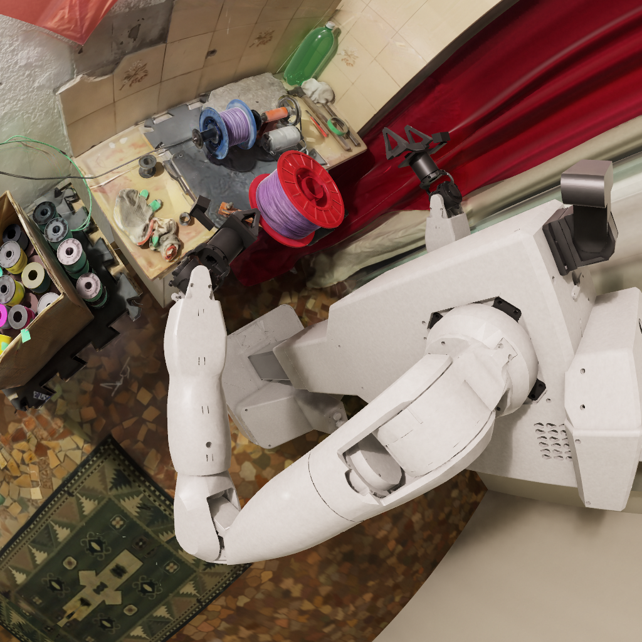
Depth reading at the thread spool near (36, 272) (centimeters)? Round it. The depth is 55 cm.
What's the depth of point (321, 365) in this frame (centimeters)? Round it. Around 80 cm.
What's the camera's distance to point (442, 213) (centimeters)? Round it. About 72 cm.
